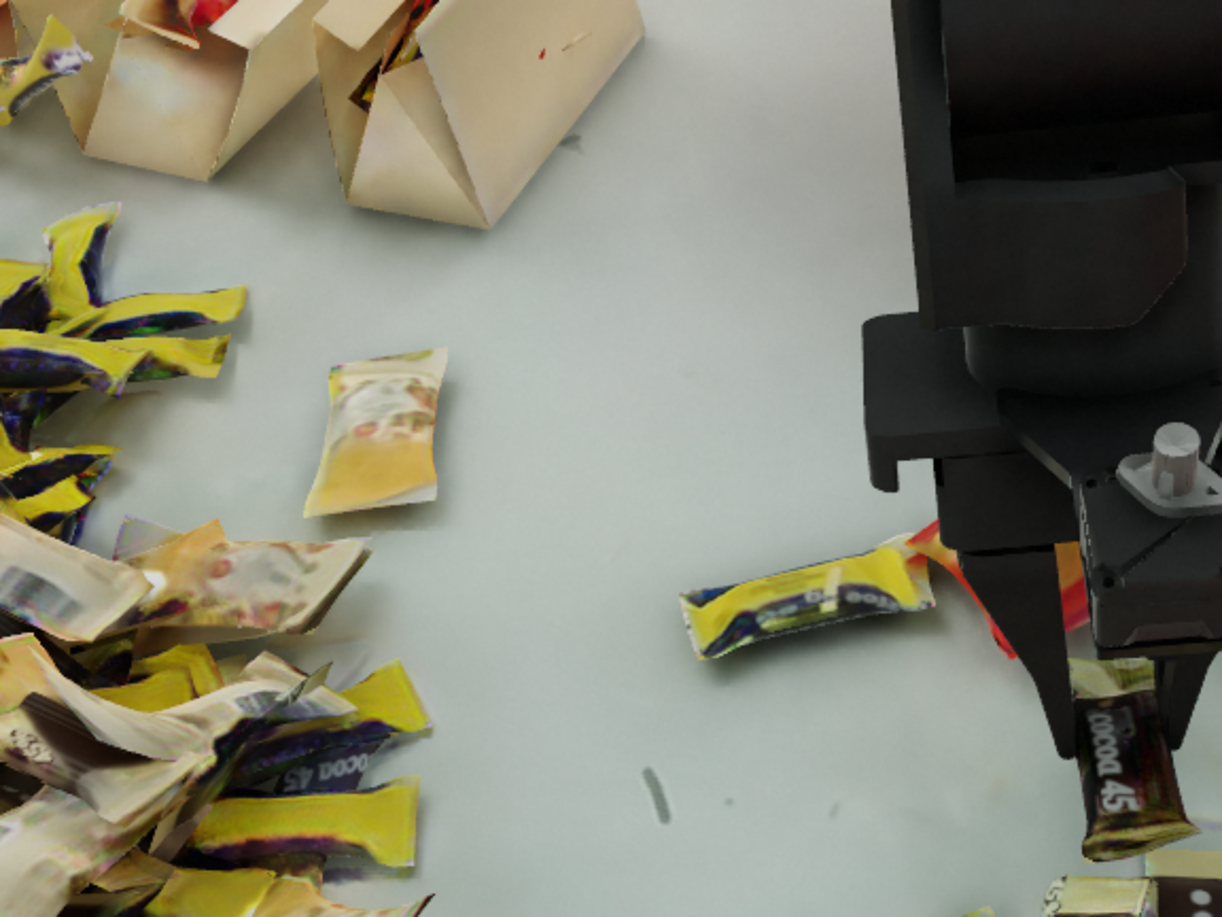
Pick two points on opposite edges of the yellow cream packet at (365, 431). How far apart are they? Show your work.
Real size ≈ 3.4 cm
Opposite edges: (327, 429), (432, 437)
Apparent size = √((432 - 327)² + (437 - 429)²) = 105 px
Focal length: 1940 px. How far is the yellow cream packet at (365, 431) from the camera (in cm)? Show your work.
Distance = focal length · real size / apparent size = 1940 · 3.4 / 105 = 62.8 cm
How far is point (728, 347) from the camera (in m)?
0.634
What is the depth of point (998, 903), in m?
0.476
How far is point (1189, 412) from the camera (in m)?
0.379
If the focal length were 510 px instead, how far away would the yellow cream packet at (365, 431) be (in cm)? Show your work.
Distance = focal length · real size / apparent size = 510 · 3.4 / 105 = 16.5 cm
